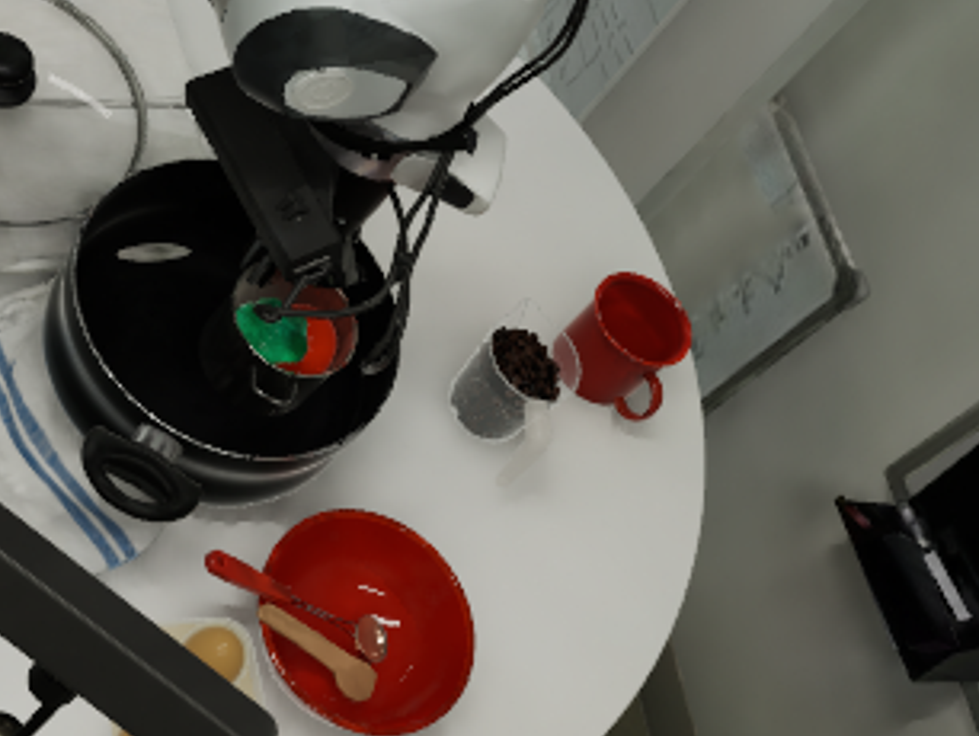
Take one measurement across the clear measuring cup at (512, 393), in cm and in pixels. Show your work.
Real span: about 10.7 cm
Endpoints: (472, 434), (569, 338)
Apparent span = sqrt((569 - 472)^2 + (434 - 338)^2) = 136 px
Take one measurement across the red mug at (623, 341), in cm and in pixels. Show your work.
Real span: about 11.2 cm
Endpoints: (594, 402), (654, 281)
Apparent span = sqrt((654 - 594)^2 + (402 - 281)^2) = 135 px
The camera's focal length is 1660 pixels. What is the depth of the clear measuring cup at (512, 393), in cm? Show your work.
Depth = focal length * real span / apparent span = 1660 * 10.7 / 136 = 130.6 cm
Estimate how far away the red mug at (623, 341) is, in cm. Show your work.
Depth = focal length * real span / apparent span = 1660 * 11.2 / 135 = 137.7 cm
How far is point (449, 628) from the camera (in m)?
1.169
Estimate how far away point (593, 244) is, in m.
1.493
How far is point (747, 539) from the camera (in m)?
1.984
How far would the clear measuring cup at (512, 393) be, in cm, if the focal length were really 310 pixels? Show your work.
Depth = focal length * real span / apparent span = 310 * 10.7 / 136 = 24.4 cm
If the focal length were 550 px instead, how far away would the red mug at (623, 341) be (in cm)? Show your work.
Depth = focal length * real span / apparent span = 550 * 11.2 / 135 = 45.6 cm
